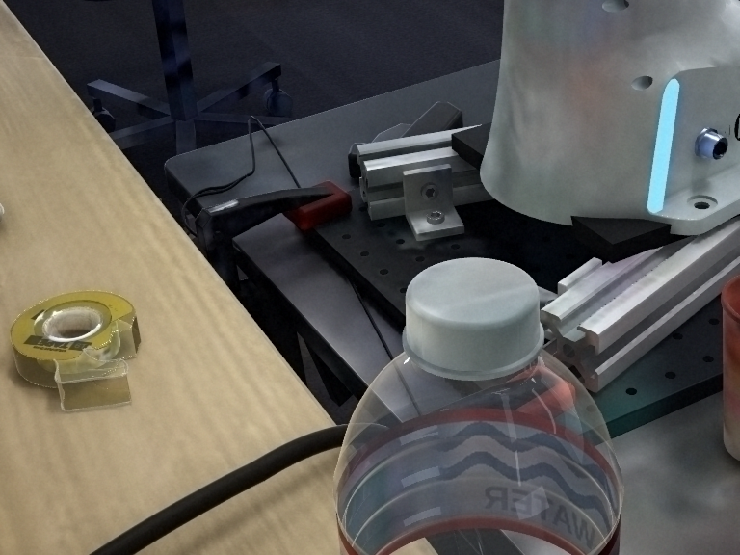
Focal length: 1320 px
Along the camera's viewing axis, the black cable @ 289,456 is 48.9 cm out.
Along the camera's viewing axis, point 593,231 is 72.8 cm out.
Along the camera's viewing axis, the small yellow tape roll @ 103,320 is 58.8 cm out.
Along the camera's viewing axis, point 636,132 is 71.5 cm out.
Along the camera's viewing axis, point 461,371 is 26.0 cm out.
